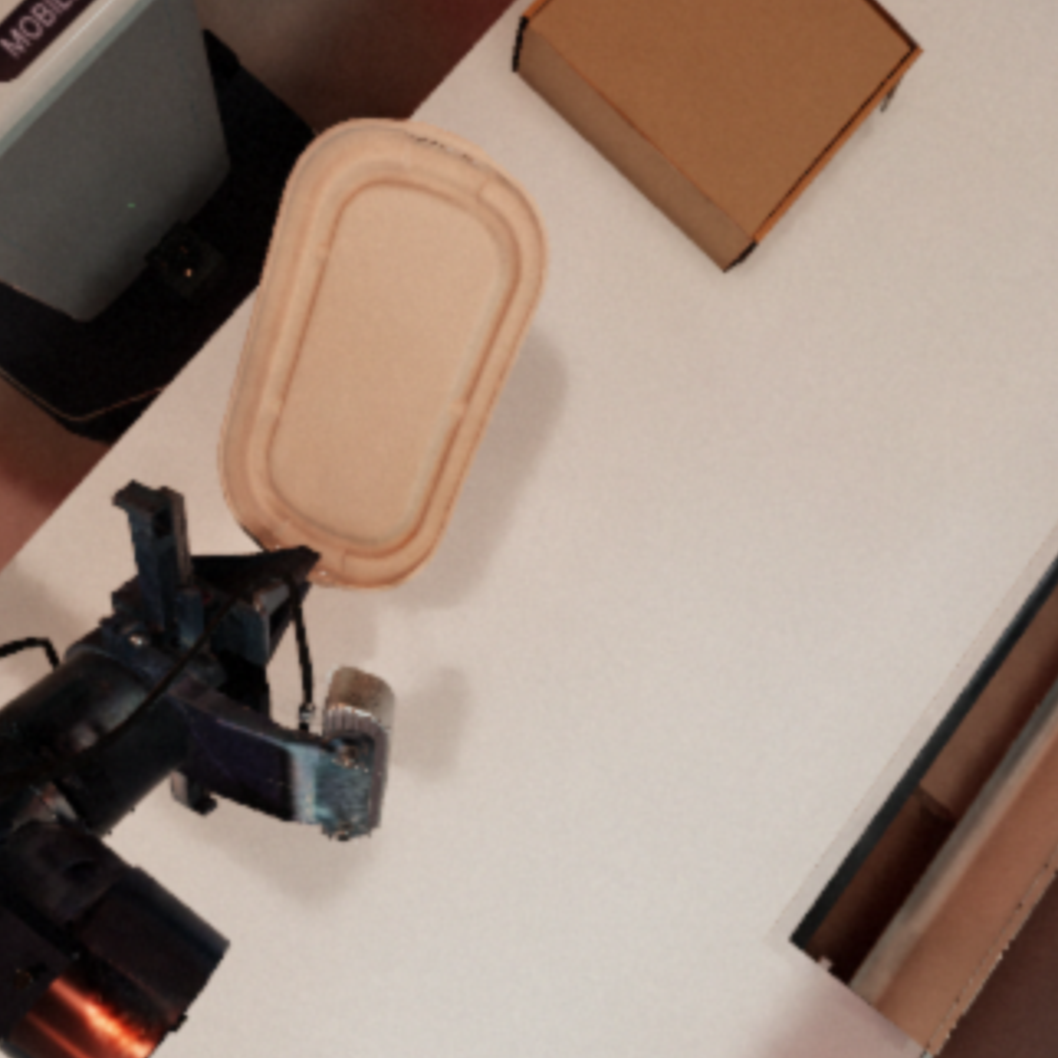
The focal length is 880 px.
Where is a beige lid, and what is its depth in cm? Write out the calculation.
Position in the image: (399, 244)
Edge pixels: (288, 548), (458, 135)
Apparent size = √((458 - 288)² + (548 - 135)²) = 447 px
Actual size ≈ 19.9 cm
Distance from the camera = focal length × actual size / apparent size = 880 × 19.9 / 447 = 39.2 cm
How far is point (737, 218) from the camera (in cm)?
57.4
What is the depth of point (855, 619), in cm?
64.5
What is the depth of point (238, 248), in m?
1.174
